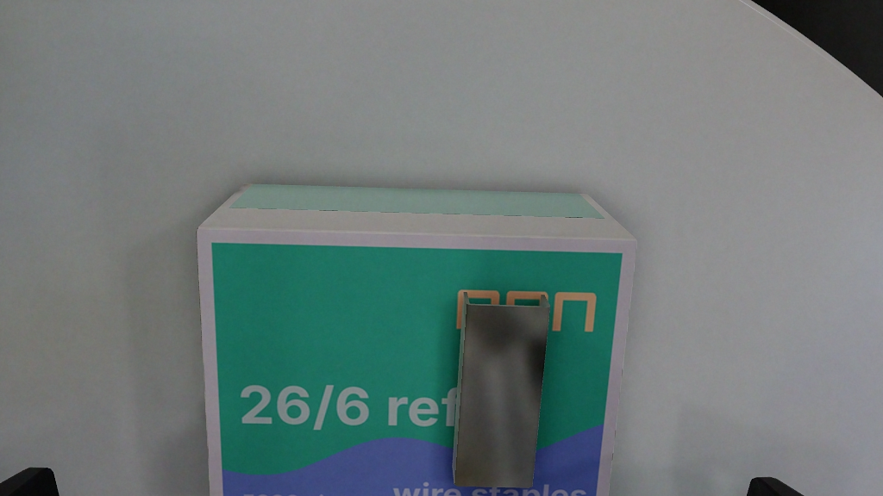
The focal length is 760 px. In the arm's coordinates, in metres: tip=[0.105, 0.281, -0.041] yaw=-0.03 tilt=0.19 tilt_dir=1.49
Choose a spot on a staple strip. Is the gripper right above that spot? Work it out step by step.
Staple strip: pixel (502, 338)
Spot straight below the gripper: (407, 440)
Gap right in the picture ≈ 0.013 m
Gap up in the picture ≈ 0.020 m
Picture right, in the arm's axes = (cos(yaw), sin(yaw)) = (cos(-0.03), sin(-0.03)) = (1.000, -0.030)
Picture up, in the arm's axes = (-sin(yaw), cos(yaw)) = (0.030, 1.000)
Move = gap right × picture right + gap up × picture up = 0.013 × (1.000, -0.030) + 0.020 × (0.030, 1.000) = (0.014, 0.020) m
Target = tip + move = (0.105, 0.281) + (0.014, 0.020) = (0.119, 0.301) m
Length of the move = √(0.014² + 0.020²) = 0.024 m
Lined up (within 0.02 m)? 0.024 ≥ 0.02, so no
